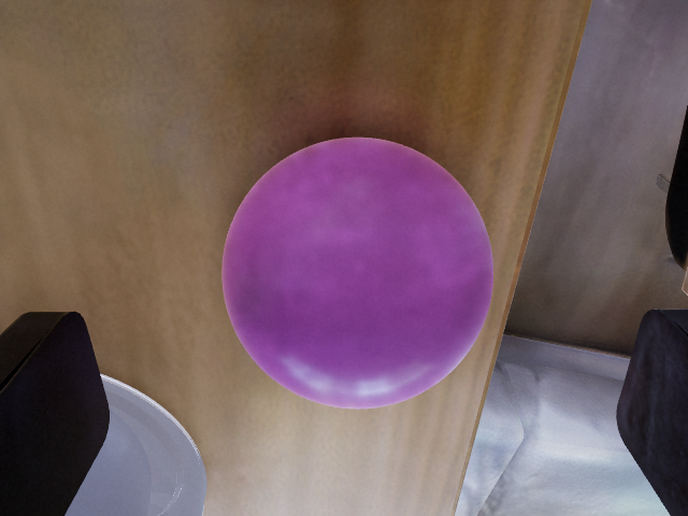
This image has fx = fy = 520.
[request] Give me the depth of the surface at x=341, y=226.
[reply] 2.9 inches
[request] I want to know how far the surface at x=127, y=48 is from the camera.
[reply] 4.1 inches
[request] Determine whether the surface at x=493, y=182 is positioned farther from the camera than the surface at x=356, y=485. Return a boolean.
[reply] False
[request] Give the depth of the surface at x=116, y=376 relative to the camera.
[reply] 5.7 inches
